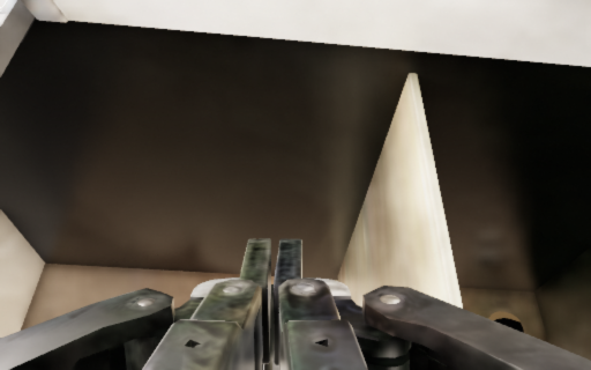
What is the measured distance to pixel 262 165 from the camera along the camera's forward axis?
0.282m

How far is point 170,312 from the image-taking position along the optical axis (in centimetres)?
9.7

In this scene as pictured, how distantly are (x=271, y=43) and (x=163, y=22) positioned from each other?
47 millimetres

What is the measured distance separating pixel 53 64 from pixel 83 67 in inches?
0.55

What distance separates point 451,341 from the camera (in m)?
0.083

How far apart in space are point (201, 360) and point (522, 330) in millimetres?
403

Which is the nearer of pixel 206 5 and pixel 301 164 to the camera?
pixel 206 5

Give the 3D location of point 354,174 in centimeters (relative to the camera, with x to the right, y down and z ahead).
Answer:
(3.6, -0.7, 28.6)

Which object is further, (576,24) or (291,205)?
(291,205)

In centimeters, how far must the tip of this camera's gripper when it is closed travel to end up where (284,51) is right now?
10.7

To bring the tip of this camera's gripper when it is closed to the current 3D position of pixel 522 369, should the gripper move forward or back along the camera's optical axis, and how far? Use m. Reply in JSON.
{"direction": "back", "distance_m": 0.076}

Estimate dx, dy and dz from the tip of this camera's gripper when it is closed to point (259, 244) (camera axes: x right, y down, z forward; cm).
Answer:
(-0.5, -0.8, -0.9)

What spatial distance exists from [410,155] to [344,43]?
57 mm

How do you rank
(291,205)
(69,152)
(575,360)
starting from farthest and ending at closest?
(291,205), (69,152), (575,360)

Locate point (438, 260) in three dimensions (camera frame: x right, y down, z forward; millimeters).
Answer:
(52, 27, 169)

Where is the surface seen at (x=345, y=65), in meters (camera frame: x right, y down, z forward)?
(0.023, -0.056, 0.218)

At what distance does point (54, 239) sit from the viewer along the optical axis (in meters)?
0.369

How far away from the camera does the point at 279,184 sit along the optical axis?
0.298 meters

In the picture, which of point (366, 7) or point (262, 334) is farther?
point (366, 7)

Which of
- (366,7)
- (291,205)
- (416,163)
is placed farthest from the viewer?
(291,205)

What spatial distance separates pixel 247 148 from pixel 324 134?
0.046 meters

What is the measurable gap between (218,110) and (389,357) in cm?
17.5

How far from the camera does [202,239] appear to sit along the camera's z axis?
36.2 cm

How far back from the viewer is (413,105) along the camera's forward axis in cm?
21.0

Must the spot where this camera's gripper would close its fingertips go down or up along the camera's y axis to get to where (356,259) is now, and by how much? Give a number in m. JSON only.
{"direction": "down", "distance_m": 0.026}

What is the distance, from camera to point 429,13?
17.1 centimetres

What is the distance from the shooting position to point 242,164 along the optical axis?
282 millimetres
